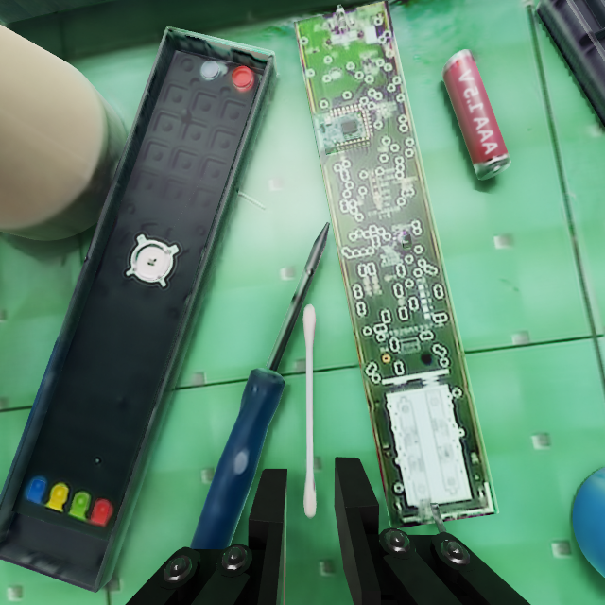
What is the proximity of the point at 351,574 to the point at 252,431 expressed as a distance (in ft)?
0.16

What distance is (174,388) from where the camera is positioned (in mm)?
104

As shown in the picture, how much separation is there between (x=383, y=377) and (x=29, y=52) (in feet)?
0.49

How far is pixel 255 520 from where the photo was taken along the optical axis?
0.06 meters

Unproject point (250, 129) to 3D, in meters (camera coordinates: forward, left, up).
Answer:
(0.102, 0.019, 0.065)

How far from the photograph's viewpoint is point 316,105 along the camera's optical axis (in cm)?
10.5

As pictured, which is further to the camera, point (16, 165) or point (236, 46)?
point (236, 46)

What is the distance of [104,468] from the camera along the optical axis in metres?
0.10

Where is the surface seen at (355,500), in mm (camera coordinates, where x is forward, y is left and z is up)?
(64, -13, -46)

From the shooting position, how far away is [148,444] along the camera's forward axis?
0.325 ft

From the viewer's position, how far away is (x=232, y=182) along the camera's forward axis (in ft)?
0.33

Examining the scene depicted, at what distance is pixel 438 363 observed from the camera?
97mm

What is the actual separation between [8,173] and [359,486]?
132 mm

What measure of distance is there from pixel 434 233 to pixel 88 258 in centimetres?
12.8

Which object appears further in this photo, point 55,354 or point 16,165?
point 55,354

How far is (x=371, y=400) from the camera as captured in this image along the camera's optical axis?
9.8 cm
